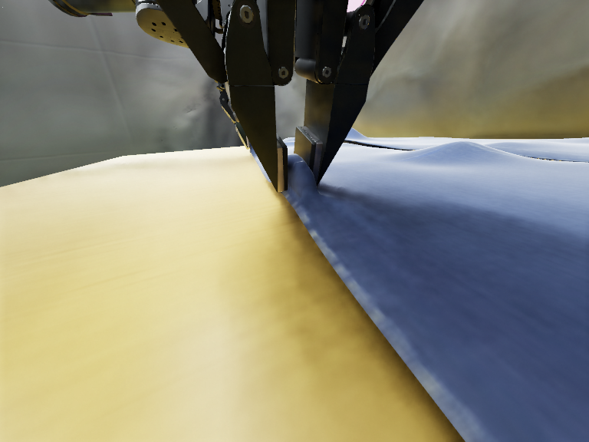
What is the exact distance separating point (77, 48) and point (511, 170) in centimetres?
135.5

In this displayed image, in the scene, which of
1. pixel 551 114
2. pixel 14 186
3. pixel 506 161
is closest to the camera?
pixel 506 161

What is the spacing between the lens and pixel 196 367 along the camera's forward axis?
0.04 meters

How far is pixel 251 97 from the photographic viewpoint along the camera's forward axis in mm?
64

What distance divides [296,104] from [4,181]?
128.2 cm

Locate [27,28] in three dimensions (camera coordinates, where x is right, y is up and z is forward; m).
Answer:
(-0.965, 0.699, 0.722)

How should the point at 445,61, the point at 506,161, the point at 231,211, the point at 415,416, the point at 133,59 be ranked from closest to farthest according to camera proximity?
the point at 415,416
the point at 231,211
the point at 506,161
the point at 445,61
the point at 133,59

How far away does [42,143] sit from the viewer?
2.691ft

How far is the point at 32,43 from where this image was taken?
737mm

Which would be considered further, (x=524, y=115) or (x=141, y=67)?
(x=141, y=67)

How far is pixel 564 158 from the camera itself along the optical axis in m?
0.17

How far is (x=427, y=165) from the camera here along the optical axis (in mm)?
169

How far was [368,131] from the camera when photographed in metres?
0.80

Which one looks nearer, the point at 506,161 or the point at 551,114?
the point at 506,161

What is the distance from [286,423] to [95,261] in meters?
0.08

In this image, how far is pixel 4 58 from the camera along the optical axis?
715mm

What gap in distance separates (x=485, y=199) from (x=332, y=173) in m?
0.09

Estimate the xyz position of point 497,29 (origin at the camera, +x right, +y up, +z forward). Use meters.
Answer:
(0.382, 0.360, 0.375)

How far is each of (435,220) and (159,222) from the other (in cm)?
12.1

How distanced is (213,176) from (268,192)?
105 millimetres

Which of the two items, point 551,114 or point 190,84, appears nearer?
point 551,114

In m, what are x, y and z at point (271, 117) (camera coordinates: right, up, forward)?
(-0.008, 0.036, 0.069)

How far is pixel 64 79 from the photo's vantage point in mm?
800
